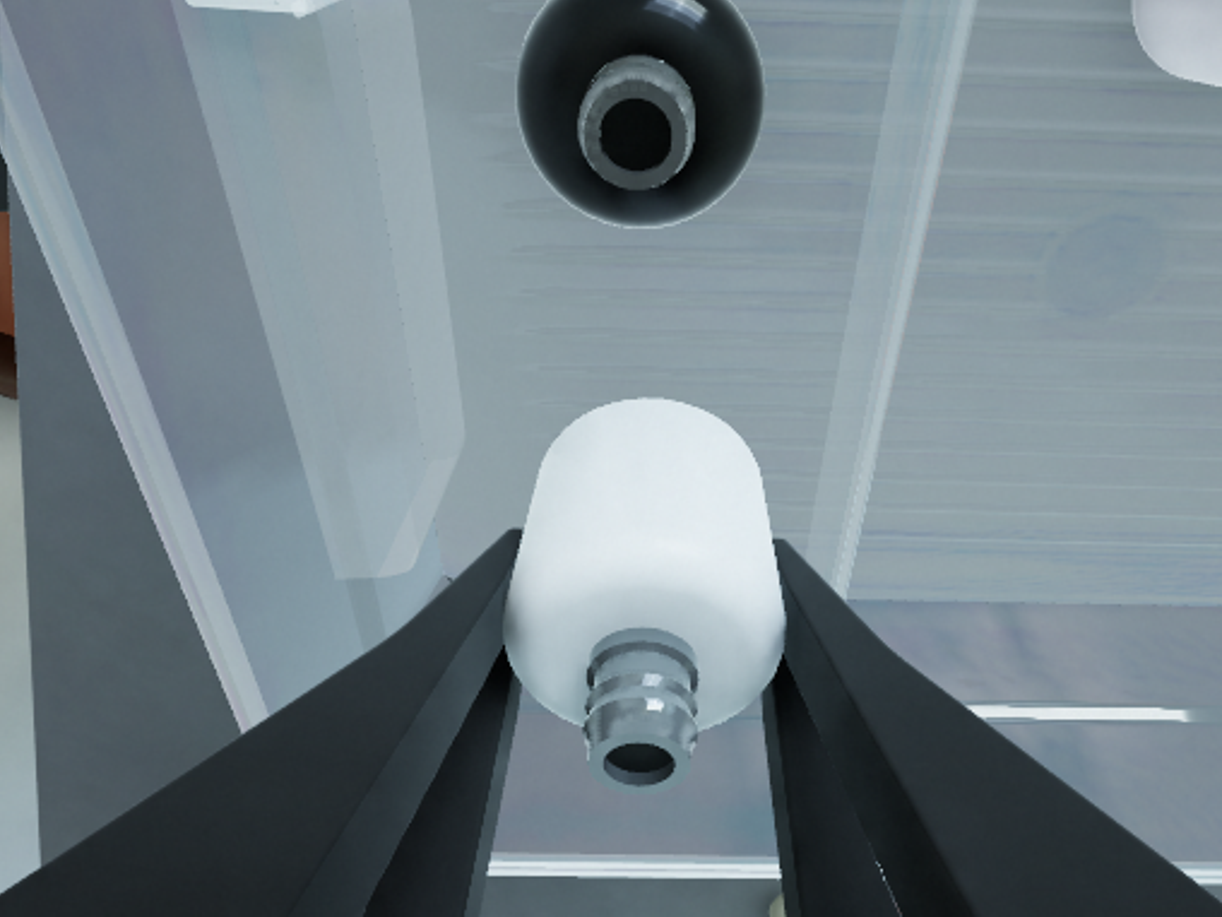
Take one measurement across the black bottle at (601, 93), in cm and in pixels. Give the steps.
Actual size ≈ 3.0 cm
Edges: (514, 93), (764, 93)
Size in pixels = 764 − 514 = 250 px
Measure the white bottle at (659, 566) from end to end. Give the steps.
Actual size ≈ 4.9 cm
Edges: (603, 784), (700, 409)
Size in pixels = √((700 − 603)² + (784 − 409)²) = 387 px
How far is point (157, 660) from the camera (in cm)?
18.8
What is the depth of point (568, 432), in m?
0.106
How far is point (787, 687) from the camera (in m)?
0.097
